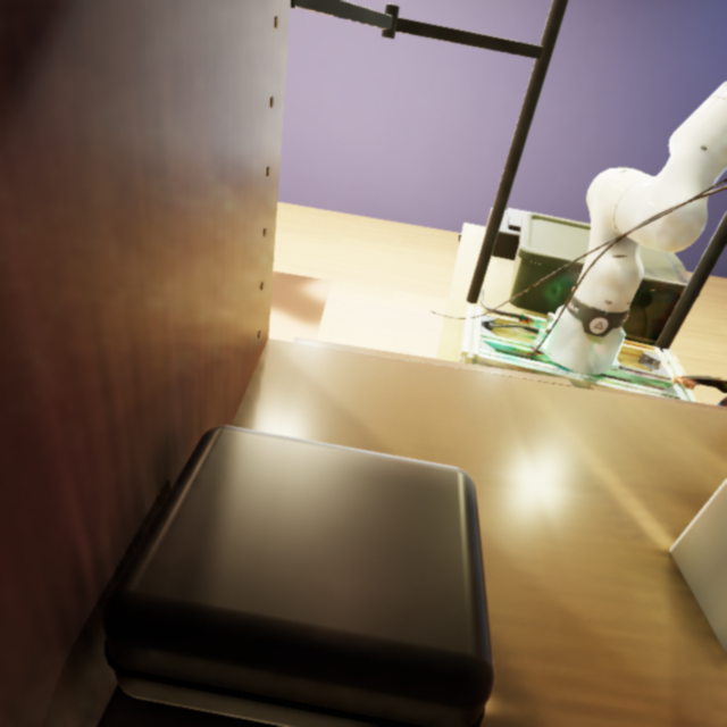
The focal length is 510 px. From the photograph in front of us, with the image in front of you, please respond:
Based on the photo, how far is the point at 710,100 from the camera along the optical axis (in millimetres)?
876

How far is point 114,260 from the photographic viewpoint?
0.112 meters

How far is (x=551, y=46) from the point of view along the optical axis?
108.4cm

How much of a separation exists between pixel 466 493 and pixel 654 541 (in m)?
0.142

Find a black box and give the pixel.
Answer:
(294,571)

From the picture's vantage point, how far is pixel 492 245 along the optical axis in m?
1.319

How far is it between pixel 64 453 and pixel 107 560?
4.6cm

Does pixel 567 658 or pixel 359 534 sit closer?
pixel 359 534

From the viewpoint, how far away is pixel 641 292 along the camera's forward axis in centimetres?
130.4

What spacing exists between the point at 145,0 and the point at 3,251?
0.224ft

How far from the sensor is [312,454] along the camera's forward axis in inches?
6.81

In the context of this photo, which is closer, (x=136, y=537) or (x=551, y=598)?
(x=136, y=537)

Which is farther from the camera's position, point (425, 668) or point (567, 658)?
point (567, 658)

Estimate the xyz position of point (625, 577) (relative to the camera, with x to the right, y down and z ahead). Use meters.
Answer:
(0.117, 0.096, 0.228)

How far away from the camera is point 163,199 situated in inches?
5.27

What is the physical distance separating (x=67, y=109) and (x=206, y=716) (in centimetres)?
15.1

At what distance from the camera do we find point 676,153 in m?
0.879

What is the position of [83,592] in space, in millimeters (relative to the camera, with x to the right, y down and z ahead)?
(-68, 56, 124)
